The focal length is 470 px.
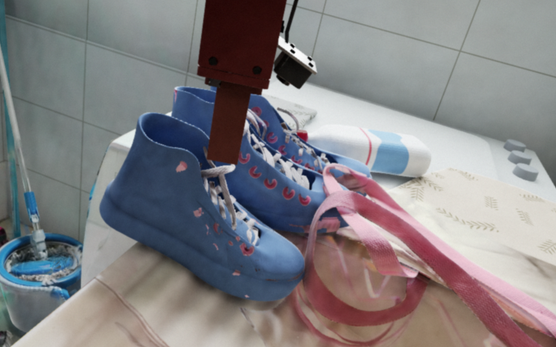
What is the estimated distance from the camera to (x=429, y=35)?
3.610ft

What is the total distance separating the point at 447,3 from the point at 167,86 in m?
0.782

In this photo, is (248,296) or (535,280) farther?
(535,280)

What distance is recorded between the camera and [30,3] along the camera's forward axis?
4.666ft

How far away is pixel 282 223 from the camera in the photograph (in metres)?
0.509

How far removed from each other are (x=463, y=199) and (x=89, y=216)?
0.561m

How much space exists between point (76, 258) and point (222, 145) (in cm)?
122.2

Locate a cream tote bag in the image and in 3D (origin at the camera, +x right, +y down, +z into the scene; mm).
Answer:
(537, 266), at (311, 112, 557)

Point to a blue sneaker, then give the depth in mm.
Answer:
[252,258], 440 mm

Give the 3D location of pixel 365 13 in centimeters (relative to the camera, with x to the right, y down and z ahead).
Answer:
(21.1, -38.6, 112.8)

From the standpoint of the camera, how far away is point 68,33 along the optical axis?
1.417 metres

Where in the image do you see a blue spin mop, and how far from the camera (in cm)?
(34, 266), 132.5 cm

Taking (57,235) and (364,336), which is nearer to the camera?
(364,336)

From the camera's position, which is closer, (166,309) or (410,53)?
(166,309)

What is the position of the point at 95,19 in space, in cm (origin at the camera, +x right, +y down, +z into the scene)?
(-53.3, -45.2, 137.0)

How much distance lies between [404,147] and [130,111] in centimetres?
98.8

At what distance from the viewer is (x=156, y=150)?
39.1cm

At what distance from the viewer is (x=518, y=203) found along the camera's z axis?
73.1 centimetres

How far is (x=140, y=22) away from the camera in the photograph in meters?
1.328

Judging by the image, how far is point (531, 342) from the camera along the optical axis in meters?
0.421
